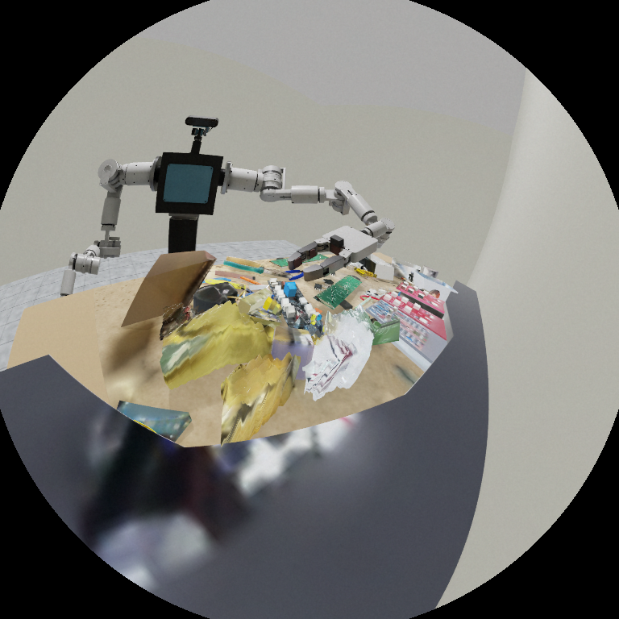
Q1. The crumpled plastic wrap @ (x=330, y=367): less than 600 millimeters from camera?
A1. yes

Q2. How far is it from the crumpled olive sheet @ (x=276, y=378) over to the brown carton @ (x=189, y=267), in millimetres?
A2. Roughly 296 millimeters.

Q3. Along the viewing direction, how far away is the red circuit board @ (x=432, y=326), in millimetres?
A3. Estimated at 514 millimeters.

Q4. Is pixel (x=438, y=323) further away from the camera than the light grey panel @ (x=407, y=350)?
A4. yes

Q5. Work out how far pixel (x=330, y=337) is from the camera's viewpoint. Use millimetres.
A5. Approximately 301 millimeters.

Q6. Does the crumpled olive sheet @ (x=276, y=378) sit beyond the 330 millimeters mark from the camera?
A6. no

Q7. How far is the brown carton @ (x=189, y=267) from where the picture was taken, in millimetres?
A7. About 374 millimeters.

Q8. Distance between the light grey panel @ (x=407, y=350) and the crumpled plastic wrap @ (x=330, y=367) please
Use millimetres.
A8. Roughly 225 millimeters.

